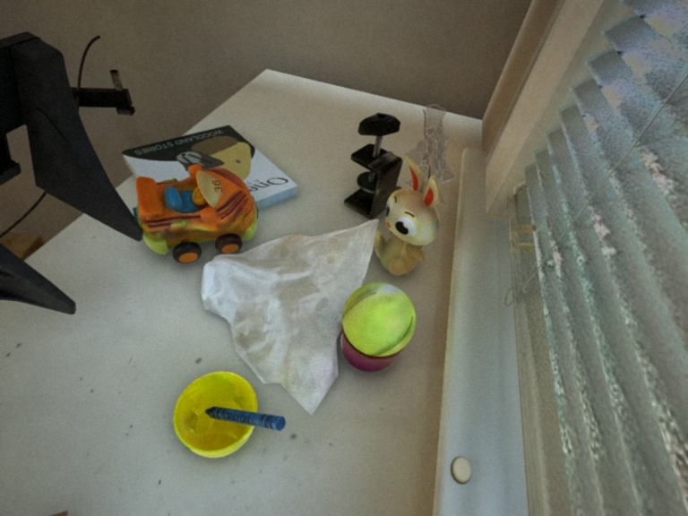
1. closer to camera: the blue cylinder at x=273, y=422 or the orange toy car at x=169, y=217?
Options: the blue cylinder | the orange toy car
the blue cylinder
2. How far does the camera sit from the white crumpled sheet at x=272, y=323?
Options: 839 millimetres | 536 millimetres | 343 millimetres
343 millimetres
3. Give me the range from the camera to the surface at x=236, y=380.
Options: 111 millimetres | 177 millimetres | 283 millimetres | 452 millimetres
283 millimetres
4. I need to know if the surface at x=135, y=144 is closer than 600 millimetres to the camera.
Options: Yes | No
No
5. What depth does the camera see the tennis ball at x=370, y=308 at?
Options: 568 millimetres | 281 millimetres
281 millimetres
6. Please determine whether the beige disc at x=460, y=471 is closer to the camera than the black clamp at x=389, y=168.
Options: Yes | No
Yes
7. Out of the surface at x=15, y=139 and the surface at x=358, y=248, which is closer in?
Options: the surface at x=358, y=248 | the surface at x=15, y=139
the surface at x=358, y=248
